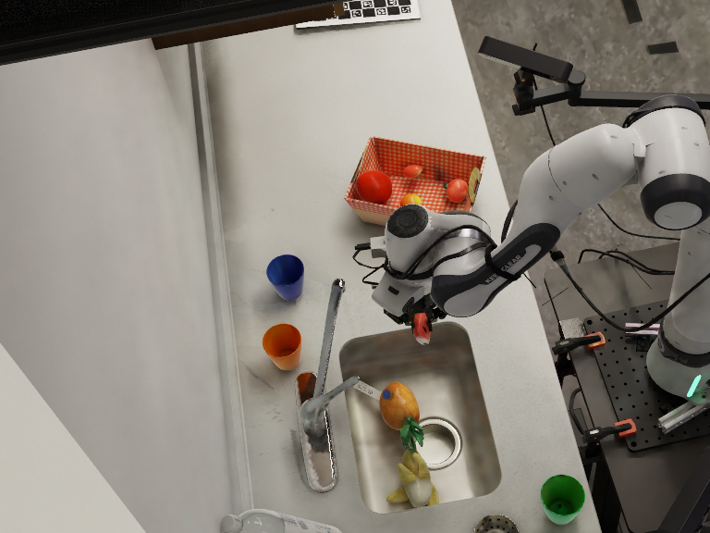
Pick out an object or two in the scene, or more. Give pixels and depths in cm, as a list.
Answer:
- green plastic cup (564, 489): 207.3 cm
- red tomato (365, 182): 237.4 cm
- faucet spout (335, 302): 216.6 cm
- orange plastic cup (287, 345): 231.8 cm
- blue plastic cup (282, 266): 238.2 cm
- orange toy fruit (391, 408): 231.8 cm

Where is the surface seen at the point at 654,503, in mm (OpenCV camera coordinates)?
(564, 446, 2136)

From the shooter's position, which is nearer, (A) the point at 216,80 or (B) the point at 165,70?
(B) the point at 165,70

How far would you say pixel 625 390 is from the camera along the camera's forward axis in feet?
7.395

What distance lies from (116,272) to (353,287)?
1010 mm

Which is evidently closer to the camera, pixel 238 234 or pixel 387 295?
pixel 387 295

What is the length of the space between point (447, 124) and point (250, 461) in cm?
91.1

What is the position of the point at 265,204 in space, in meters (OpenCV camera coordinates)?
(-0.199, -0.137, 2.533)

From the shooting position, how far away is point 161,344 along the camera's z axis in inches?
64.55

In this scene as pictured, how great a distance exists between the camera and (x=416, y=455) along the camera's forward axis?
2248mm

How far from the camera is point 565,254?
3423mm

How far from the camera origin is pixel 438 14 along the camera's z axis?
279.8cm

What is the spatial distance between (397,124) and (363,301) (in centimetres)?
47.8

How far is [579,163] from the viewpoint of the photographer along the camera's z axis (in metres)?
1.695

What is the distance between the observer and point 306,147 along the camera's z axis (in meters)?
2.611

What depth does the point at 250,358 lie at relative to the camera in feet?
7.624

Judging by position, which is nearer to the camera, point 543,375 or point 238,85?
point 543,375

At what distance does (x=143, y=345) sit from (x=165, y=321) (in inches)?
7.66
